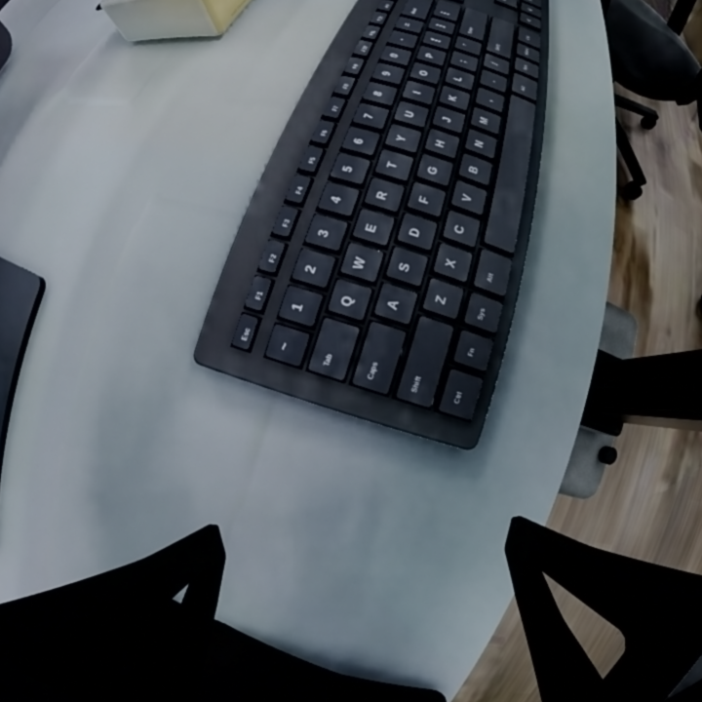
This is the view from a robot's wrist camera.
Question: Estimate depth: the point at (448, 58).
Answer: 183 millimeters

Question: Looking at this photo, would you say the black keyboard at (346, 250) is nearer to the camera than the point at (612, 676)?
Answer: No

Question: How far is the point at (284, 167) from where the picture was taken?
Answer: 175 millimeters

Question: The point at (572, 451) — depth?
Answer: 735 millimeters

